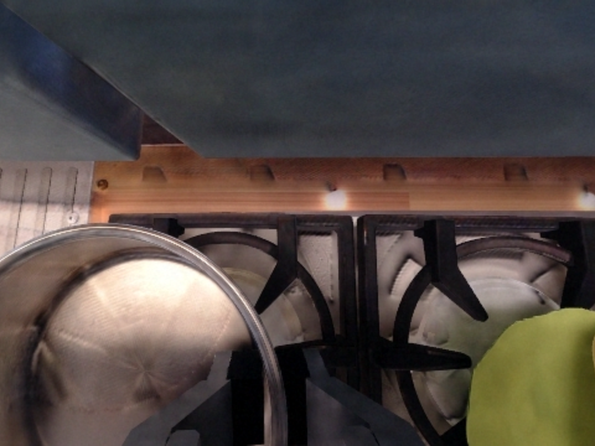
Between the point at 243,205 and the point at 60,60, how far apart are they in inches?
4.22

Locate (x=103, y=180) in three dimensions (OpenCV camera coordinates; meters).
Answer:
(-0.129, -0.028, 0.152)

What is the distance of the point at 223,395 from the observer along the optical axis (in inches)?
2.42

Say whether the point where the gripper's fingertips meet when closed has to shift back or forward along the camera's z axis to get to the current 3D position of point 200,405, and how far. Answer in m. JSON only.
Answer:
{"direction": "back", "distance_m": 0.031}

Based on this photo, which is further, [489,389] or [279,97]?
[489,389]

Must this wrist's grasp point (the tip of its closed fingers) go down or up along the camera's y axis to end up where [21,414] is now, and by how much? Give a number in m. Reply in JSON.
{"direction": "down", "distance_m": 0.017}

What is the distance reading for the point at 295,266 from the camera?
0.417 ft

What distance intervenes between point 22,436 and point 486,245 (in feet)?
0.668

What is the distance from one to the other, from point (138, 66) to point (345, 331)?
0.133m

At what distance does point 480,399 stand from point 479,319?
32 millimetres

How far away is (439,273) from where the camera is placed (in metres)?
0.133

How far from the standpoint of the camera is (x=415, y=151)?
0.115m

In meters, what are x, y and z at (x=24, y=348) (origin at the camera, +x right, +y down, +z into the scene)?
(-0.097, 0.045, 0.077)

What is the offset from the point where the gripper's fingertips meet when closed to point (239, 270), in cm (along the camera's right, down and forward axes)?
(-2.3, -2.2, 5.6)

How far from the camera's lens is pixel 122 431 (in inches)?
3.16

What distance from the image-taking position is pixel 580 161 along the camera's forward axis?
0.183 meters

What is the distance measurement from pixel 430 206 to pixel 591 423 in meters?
0.109

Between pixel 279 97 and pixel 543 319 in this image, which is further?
pixel 543 319

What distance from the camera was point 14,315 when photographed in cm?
7.1

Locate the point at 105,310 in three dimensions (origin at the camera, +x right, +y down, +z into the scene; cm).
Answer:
(-7.1, 3.2, 8.5)

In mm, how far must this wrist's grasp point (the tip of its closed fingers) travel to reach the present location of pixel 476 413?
91

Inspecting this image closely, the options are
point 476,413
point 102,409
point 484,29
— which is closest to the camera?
point 484,29

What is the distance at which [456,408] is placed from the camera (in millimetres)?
137

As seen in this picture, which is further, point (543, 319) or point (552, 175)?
point (552, 175)

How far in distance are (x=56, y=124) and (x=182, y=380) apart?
0.309 feet

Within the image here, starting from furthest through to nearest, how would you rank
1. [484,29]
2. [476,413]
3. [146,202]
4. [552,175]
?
[552,175]
[146,202]
[476,413]
[484,29]

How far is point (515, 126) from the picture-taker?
9.2cm
